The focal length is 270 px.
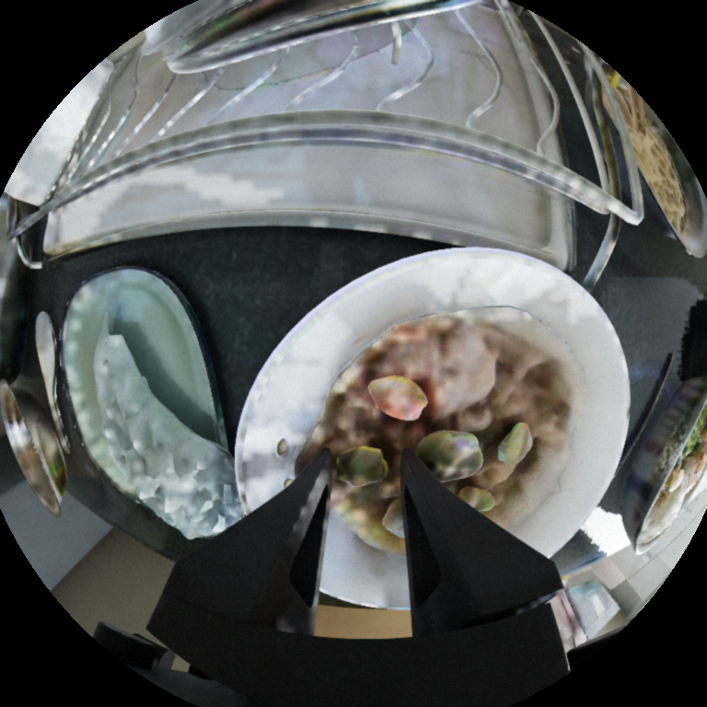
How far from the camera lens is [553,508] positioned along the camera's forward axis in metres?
0.088

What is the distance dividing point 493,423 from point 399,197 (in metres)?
0.114

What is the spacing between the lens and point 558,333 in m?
0.078

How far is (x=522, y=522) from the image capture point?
0.097 metres

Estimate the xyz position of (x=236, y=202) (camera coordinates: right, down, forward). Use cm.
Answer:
(-6.1, -7.9, 11.4)

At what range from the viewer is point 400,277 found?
62 millimetres

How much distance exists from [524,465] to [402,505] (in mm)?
70

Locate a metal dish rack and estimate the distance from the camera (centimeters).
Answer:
[595, 196], 5.0 centimeters

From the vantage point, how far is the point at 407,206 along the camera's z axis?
11.1 centimetres

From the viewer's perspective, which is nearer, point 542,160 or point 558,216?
point 542,160

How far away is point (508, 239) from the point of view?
110 millimetres

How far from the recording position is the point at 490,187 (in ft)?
0.350

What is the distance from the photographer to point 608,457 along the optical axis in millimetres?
70

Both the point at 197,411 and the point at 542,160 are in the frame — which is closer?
the point at 542,160

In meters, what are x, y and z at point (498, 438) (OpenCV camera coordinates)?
(0.066, 0.039, 0.105)

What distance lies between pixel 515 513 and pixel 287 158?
21.6cm

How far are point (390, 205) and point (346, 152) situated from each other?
0.125 ft

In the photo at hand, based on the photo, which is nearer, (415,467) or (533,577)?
(533,577)
